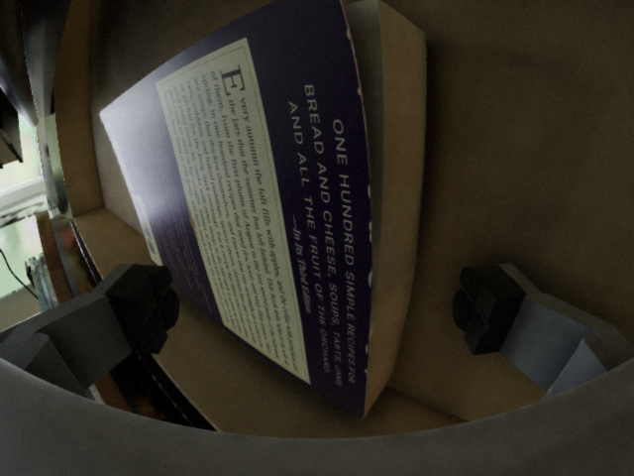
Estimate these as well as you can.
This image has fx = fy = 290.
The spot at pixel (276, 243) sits 8.2 cm from the camera.
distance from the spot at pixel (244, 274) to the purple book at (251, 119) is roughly 5.9 cm
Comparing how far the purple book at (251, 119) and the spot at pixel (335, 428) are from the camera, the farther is the spot at pixel (335, 428).
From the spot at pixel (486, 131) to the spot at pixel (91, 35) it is 54.7 cm.
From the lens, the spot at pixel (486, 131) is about 6.6 cm away.
